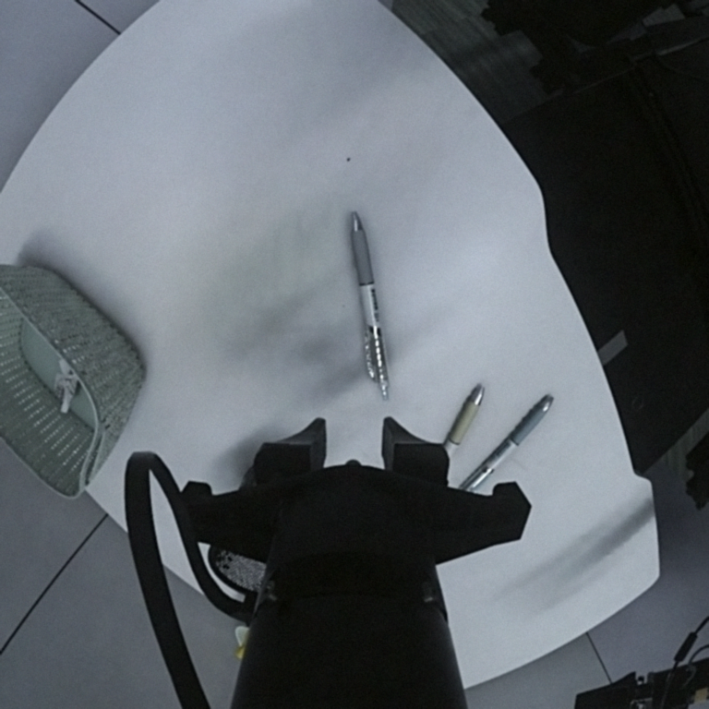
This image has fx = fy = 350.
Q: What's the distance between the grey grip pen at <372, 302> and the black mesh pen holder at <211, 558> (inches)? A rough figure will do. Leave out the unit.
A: 9
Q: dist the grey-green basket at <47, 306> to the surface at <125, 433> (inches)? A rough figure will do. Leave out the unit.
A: 6
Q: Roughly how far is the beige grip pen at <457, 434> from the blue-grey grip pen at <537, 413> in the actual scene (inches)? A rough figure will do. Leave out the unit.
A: 3
